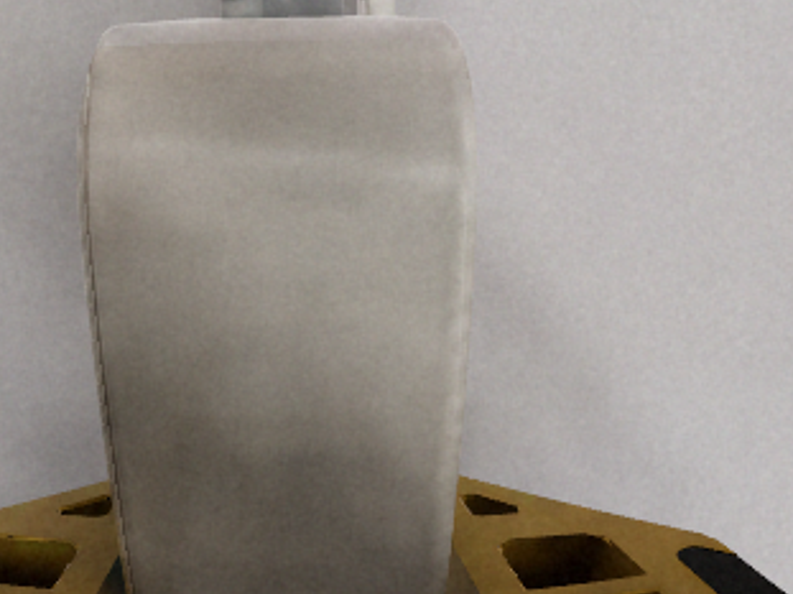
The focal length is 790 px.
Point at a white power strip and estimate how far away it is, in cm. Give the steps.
Position in the image: (243, 457)
Edge pixels: (102, 434), (460, 434)
Size in the image = 460 − 102 = 358 px
True size ≈ 2.6 cm
Distance = focal length × true size ÷ size in the image = 790 × 2.6 ÷ 358 = 5.7 cm
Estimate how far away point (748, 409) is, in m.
0.142
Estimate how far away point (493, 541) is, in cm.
6.9
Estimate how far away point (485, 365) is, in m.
0.138
